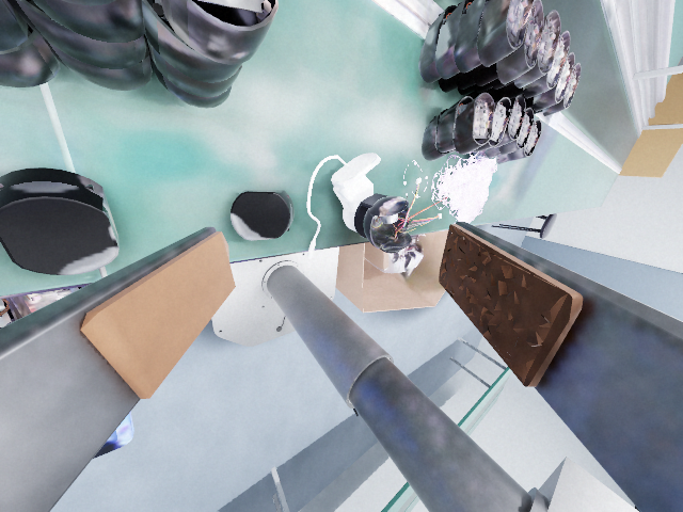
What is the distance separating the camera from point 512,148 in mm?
498

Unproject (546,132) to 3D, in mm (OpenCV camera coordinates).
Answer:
(772, -463, 818)

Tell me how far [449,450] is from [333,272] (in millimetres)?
825

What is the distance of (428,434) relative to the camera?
0.39 m

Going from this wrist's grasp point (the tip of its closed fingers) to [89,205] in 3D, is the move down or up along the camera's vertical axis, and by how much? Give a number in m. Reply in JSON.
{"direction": "up", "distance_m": 0.046}

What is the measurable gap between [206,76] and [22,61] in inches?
4.68

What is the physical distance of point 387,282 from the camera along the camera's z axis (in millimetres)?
1704

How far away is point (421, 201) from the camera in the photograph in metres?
0.52

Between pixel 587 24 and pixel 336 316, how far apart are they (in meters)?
1.22

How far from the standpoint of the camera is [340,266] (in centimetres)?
136.4

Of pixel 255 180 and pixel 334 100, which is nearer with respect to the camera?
pixel 255 180

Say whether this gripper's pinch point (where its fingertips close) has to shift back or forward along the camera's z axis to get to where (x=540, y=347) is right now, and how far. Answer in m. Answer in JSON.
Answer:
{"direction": "back", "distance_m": 0.041}

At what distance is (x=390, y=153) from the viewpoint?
41.5 centimetres

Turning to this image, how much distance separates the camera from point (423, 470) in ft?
1.18

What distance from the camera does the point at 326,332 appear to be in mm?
599

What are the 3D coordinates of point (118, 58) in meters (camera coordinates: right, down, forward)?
(-0.170, -0.151, 0.166)

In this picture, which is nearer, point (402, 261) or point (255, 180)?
point (255, 180)

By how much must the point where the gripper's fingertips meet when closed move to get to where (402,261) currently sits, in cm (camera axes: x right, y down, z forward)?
(41.8, 3.9, 138.9)

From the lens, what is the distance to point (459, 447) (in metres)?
0.37

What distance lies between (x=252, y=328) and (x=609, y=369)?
1.06m

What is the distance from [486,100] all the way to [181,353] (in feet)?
1.76

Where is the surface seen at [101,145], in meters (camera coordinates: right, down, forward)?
(-0.228, -0.105, 0.208)

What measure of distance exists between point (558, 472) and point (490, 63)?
644 mm

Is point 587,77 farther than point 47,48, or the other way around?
point 587,77

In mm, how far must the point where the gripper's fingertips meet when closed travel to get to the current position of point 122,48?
233

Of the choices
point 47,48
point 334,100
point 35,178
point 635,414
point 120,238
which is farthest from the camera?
point 334,100

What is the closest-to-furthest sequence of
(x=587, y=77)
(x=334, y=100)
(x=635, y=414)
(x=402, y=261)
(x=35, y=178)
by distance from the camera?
(x=635, y=414), (x=35, y=178), (x=334, y=100), (x=587, y=77), (x=402, y=261)
